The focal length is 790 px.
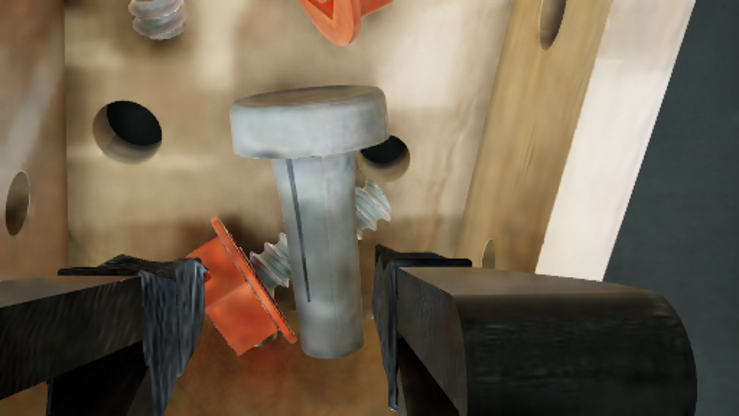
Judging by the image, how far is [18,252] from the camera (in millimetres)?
157

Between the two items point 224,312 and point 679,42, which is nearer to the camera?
point 679,42

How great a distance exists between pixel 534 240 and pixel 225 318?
0.228 ft

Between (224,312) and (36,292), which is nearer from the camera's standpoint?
(36,292)

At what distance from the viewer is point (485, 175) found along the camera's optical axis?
172mm

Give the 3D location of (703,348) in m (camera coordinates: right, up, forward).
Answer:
(0.096, -0.041, 0.227)

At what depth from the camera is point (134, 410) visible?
4.53 inches

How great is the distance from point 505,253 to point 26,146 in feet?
0.313

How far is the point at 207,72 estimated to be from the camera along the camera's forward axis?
0.568 feet

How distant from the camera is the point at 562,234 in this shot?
0.413ft

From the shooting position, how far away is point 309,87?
0.174m

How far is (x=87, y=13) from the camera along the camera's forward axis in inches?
6.56

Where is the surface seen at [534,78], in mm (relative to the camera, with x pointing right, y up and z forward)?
(30, 24, 143)

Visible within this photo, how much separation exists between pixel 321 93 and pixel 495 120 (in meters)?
0.038

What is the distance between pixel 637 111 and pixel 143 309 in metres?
0.079

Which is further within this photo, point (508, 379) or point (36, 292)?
point (36, 292)

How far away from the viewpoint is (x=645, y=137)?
11.9cm
